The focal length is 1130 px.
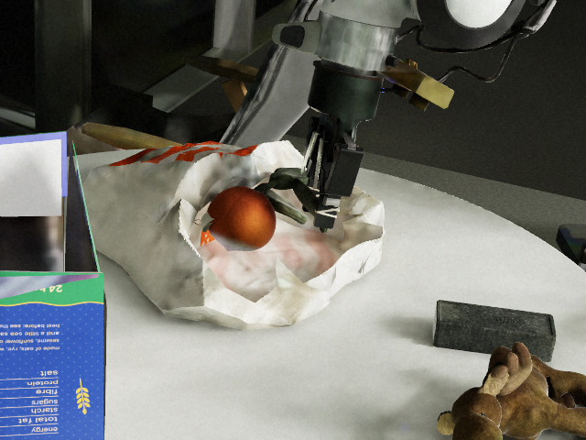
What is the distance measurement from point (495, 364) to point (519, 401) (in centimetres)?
4.5

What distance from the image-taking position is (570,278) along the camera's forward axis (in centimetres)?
136.5

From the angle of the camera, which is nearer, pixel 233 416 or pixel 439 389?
pixel 233 416

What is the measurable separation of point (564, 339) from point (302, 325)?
0.287 m

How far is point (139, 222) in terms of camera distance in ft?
4.237

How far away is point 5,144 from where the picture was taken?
1.036 meters

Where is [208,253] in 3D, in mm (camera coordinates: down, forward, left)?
(39, 1338, 100)

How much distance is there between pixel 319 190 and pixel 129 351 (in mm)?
291

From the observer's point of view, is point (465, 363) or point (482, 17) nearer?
point (482, 17)

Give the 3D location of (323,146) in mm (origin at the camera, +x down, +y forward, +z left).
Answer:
(-79, 1220, -33)

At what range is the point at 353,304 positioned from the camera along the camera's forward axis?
1.265 meters

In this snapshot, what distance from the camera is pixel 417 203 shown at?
1.521 metres

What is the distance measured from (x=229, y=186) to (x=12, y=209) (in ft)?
1.064

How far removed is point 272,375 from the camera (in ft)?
3.697

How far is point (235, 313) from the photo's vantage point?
3.852 ft

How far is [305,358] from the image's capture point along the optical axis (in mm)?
1159

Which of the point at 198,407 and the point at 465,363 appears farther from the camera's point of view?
the point at 465,363
